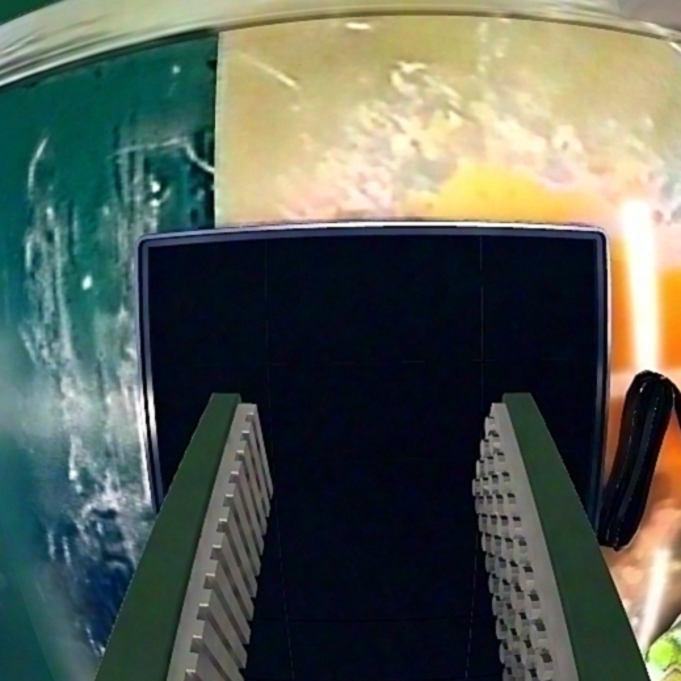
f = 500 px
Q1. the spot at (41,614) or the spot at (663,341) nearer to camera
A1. the spot at (663,341)

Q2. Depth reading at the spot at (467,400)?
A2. about 155 millimetres

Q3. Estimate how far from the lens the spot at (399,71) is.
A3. about 159 millimetres

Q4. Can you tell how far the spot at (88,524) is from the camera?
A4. about 177 millimetres

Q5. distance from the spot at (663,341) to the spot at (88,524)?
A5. about 233 millimetres

